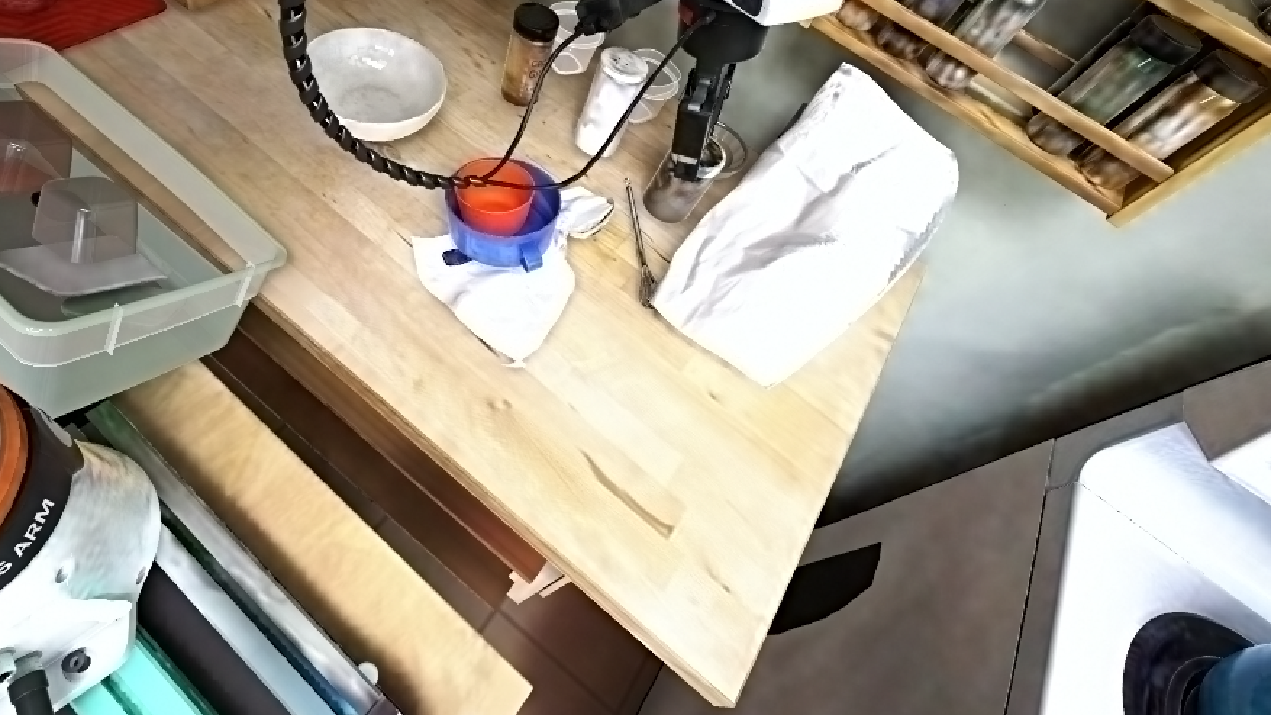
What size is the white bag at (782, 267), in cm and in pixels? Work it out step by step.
Real span ≈ 26.7 cm
Edge pixels: (709, 349), (915, 121)
Apparent span = sqrt((915 - 709)^2 + (349 - 121)^2) = 307 px
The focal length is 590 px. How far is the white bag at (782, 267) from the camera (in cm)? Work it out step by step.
Distance from the camera = focal length * real span / apparent span = 590 * 26.7 / 307 = 51.3 cm
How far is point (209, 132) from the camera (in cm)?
57.1
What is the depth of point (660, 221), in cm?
64.7
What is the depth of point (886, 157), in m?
0.521
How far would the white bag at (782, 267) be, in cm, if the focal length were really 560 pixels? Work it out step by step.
Distance from the camera = focal length * real span / apparent span = 560 * 26.7 / 307 = 48.7 cm
